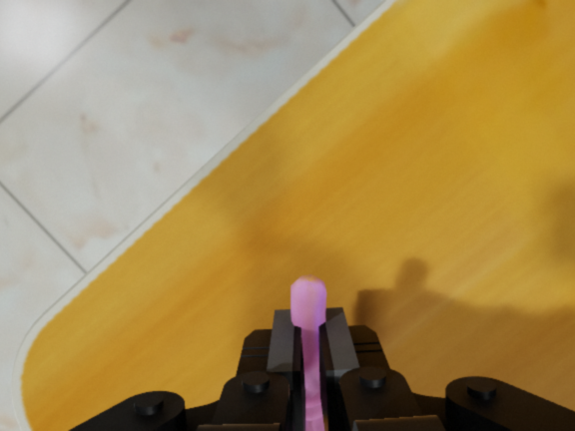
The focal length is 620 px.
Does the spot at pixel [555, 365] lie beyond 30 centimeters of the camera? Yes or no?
no
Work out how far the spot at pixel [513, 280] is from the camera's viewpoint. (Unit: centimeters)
19.7 centimeters
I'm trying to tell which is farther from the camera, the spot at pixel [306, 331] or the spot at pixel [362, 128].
the spot at pixel [362, 128]
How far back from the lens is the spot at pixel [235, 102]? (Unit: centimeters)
64.7 centimeters
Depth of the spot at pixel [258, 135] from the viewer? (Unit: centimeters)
18.8 centimeters
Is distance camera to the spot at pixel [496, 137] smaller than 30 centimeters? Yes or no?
yes
